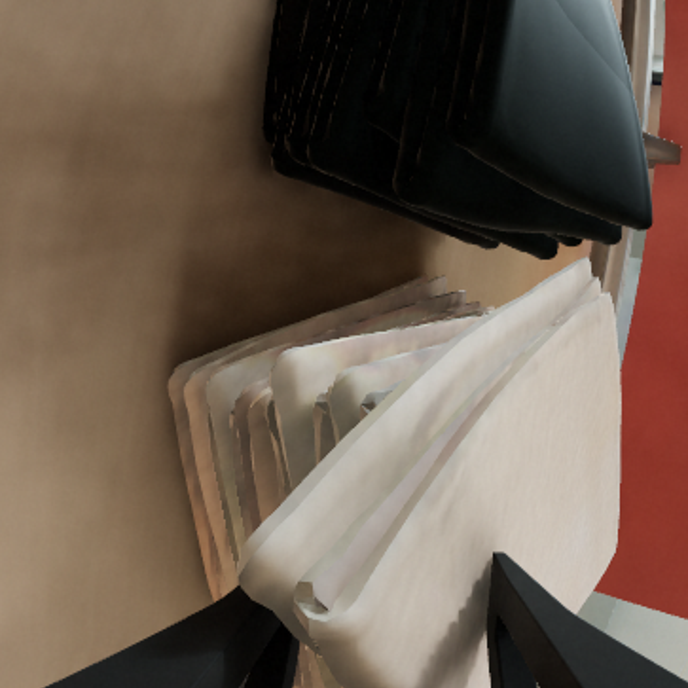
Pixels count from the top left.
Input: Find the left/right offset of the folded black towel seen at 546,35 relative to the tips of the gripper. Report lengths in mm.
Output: 53 millimeters to the right
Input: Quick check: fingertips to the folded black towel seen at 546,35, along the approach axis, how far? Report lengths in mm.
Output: ~103 millimeters
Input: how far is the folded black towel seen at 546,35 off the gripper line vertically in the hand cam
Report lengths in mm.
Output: 145 millimeters up
